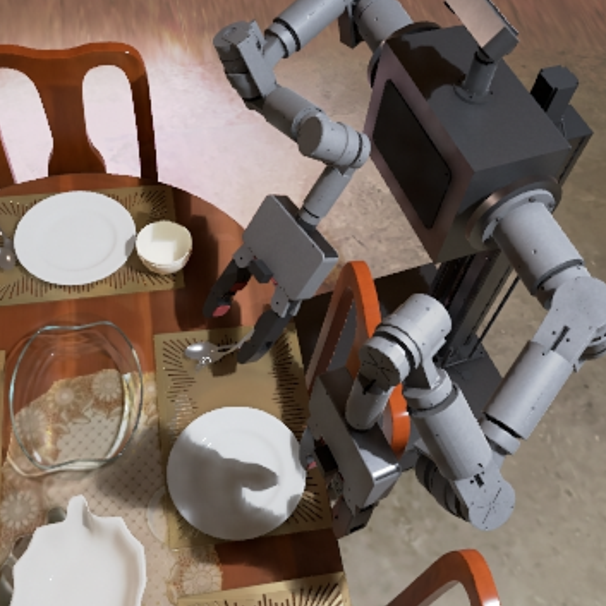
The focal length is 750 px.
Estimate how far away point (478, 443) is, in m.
0.93
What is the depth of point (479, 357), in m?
2.06
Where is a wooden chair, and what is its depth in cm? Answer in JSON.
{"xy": [79, 157], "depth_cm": 177.3}
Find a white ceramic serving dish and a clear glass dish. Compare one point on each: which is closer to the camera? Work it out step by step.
White ceramic serving dish: at (71, 569), depth: about 129.6 cm
Clear glass dish: at (54, 385), depth: about 147.6 cm
Comparison: 129.6 < 147.6
Closer to the camera: white ceramic serving dish
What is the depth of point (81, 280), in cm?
159.3
